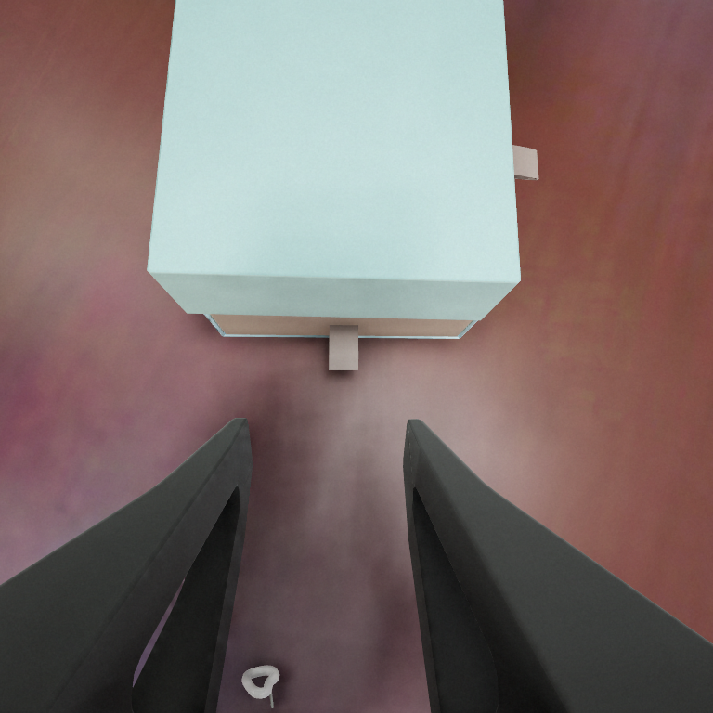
Query: Out of point x=675, y=74 and the heart earring located at x=255, y=693, which is closer in?
Result: heart earring located at x=255, y=693
Query: How far off is point x=122, y=479 from whoever took this picture, in meters? A rough figure will do.
Result: 0.18
Query: How far into the scene is point x=611, y=537, counting from the camera, in meters? A rough figure will do.
Result: 0.18
